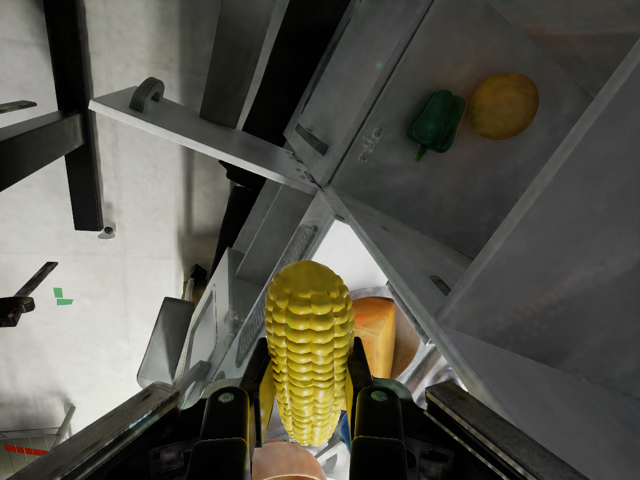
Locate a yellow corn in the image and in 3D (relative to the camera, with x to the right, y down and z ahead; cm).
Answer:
(298, 294), at (-0.7, 1.7, 11.6)

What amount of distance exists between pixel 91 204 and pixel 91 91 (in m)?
0.30

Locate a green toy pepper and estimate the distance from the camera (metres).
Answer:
(440, 136), 0.376 metres

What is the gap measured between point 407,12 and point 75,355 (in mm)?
1537

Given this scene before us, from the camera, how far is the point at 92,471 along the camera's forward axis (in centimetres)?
8.1

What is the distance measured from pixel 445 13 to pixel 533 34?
9.7 centimetres

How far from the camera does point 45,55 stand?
0.95 m

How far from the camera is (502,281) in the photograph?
0.20 meters

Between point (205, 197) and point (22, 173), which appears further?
point (205, 197)

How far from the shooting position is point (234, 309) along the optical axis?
0.56 meters

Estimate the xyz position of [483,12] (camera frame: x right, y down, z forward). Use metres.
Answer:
(0.165, -0.229, 0.374)

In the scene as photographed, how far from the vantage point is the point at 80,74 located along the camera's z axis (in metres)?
0.91

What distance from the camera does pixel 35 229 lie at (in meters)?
1.13

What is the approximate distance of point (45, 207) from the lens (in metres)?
1.11

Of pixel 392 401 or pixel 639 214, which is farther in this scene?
pixel 639 214

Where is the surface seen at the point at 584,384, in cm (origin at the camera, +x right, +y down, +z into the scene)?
(18.2, 9.9, 25.6)

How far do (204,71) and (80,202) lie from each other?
1.650 feet

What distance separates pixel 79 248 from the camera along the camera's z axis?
118.6cm

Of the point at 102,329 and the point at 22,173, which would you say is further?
the point at 102,329

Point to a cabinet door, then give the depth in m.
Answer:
[245, 149], 0.443 m
